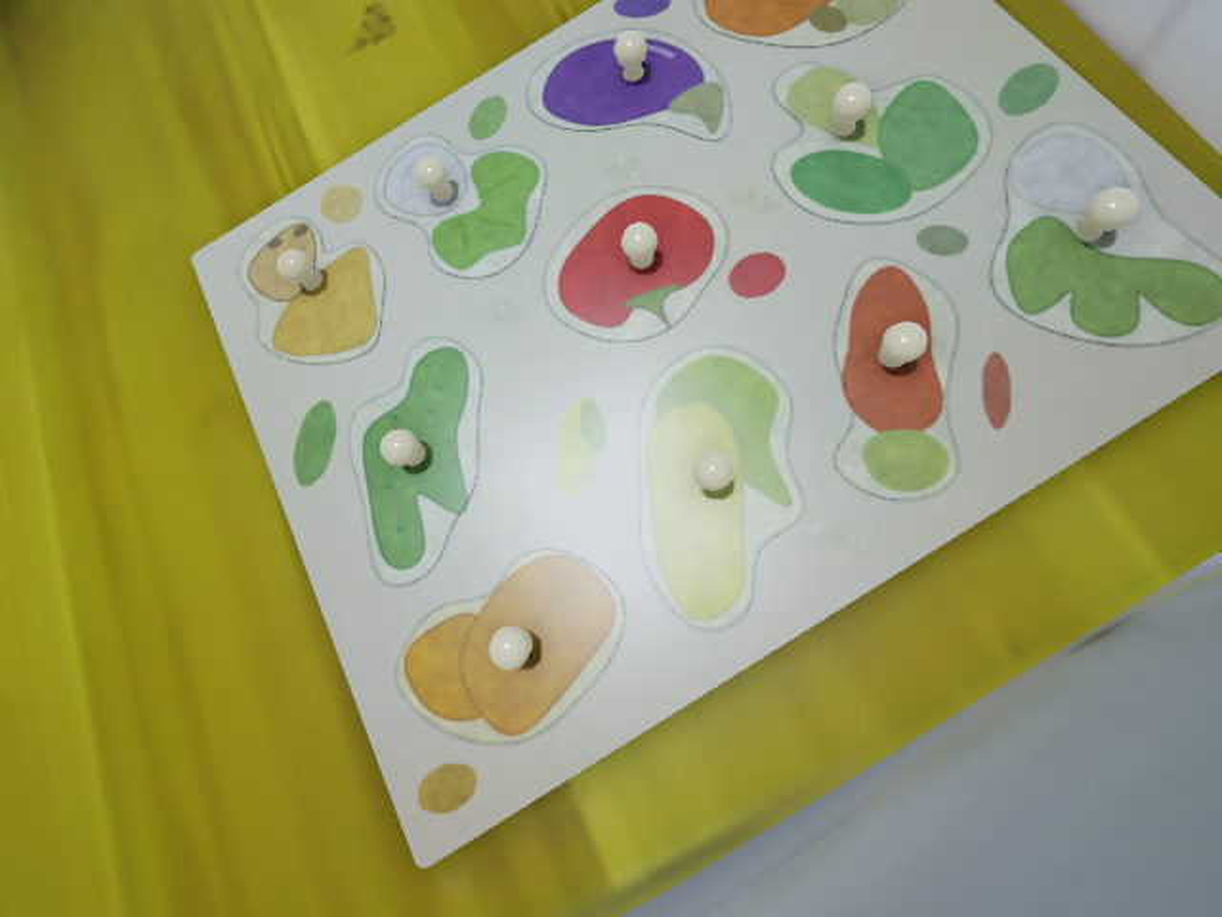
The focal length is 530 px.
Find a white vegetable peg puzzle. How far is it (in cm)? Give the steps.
Pixel: (527, 478)
Edges: (303, 564), (1081, 78)
Size in the image = sqrt((1081 - 303)**2 + (564 - 78)**2) = 917 px
Physical size ~ 29.4 cm
Distance from the camera = focal length * physical size / size in the image = 530 * 29.4 / 917 = 17.0 cm
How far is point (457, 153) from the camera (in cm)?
19.8
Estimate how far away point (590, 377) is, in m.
0.17
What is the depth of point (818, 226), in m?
0.17
